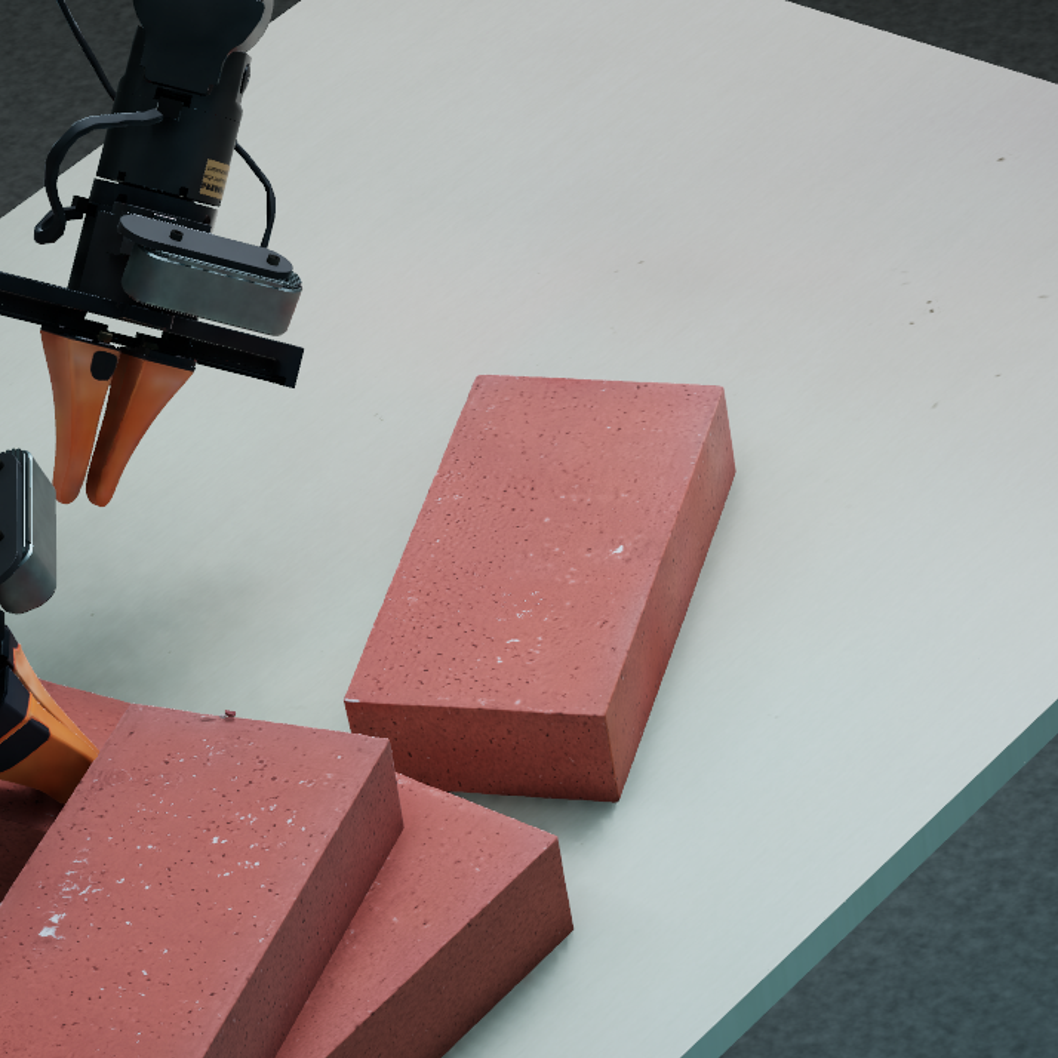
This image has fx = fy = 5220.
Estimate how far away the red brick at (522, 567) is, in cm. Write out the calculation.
Actual size ~ 12.8 cm
Opposite edges: (413, 528), (681, 624)
Apparent size = sqrt((681 - 413)**2 + (624 - 528)**2) = 285 px
Distance = focal length * actual size / apparent size = 5220 * 12.8 / 285 = 234.4 cm
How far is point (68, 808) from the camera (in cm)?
213.5
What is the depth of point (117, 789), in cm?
214.1
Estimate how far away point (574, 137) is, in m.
2.67
